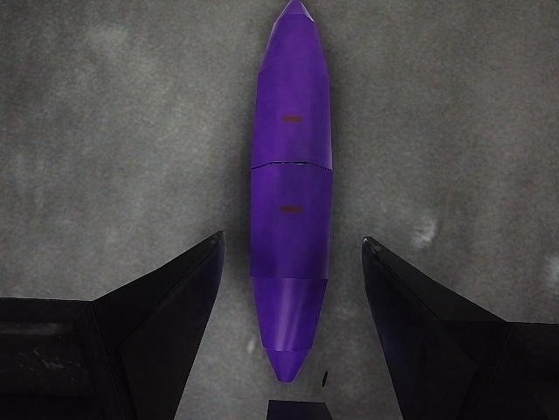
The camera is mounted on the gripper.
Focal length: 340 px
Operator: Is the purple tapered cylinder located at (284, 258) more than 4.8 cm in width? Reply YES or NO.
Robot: NO
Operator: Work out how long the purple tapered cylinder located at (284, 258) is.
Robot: 8.4 cm
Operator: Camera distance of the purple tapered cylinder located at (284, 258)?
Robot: 12.6 cm
